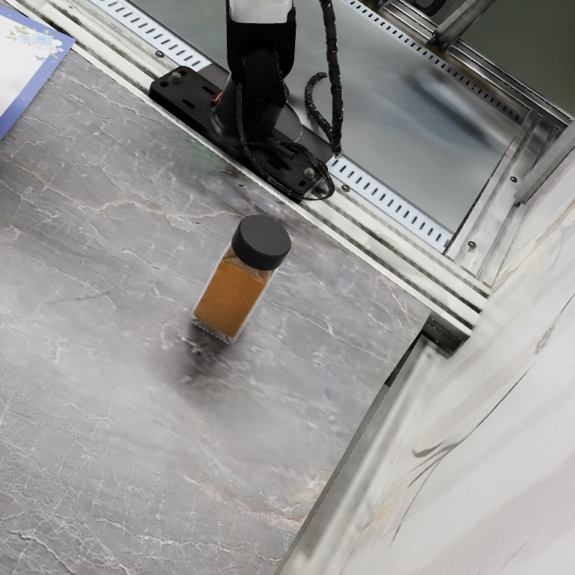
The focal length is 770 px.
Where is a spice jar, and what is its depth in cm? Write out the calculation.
Position in the image: (231, 281)
Endpoints: (208, 278), (256, 306)
Apparent span = √((256 − 208)² + (306 − 278)²) = 56 px
Real span ≈ 4.3 cm
Distance from the camera = focal length × real span / apparent span = 770 × 4.3 / 56 = 59.1 cm
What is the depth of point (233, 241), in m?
0.585
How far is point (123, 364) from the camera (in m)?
0.590
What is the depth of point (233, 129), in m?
0.789
